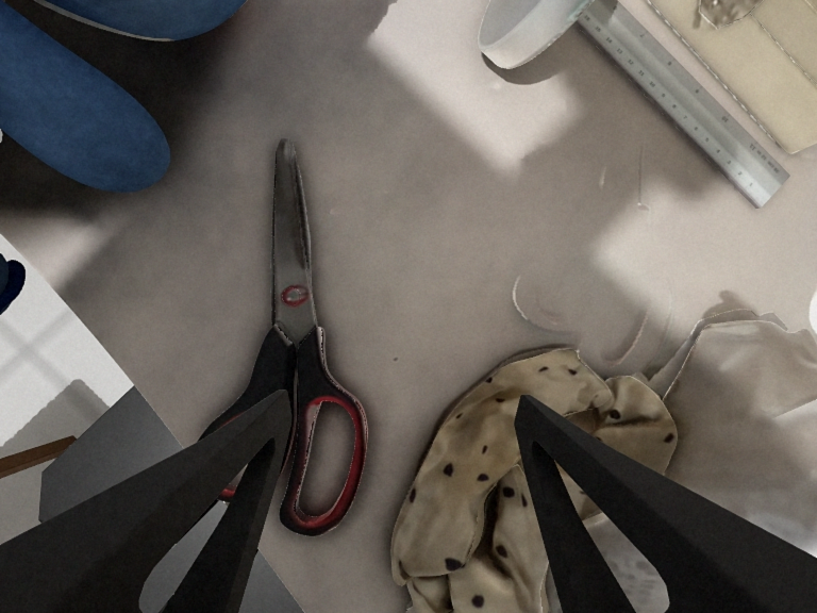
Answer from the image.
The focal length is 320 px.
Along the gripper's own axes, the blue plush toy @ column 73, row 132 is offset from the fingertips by 11.7 cm to the left, 8.4 cm up and 4.9 cm forward.
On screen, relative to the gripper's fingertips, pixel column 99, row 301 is higher.
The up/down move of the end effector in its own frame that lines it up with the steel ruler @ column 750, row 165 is 6.7 cm up.
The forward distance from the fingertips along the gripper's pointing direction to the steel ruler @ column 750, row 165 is 13.9 cm.
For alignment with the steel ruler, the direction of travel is right.
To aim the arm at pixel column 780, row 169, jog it 24.4 cm to the right and 6.5 cm up.
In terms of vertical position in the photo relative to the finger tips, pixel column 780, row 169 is further up.
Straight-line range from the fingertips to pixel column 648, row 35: 28.2 cm.
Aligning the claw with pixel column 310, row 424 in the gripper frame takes 5.0 cm to the left and 5.1 cm down.
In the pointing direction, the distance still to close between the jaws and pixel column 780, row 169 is 13.9 cm.
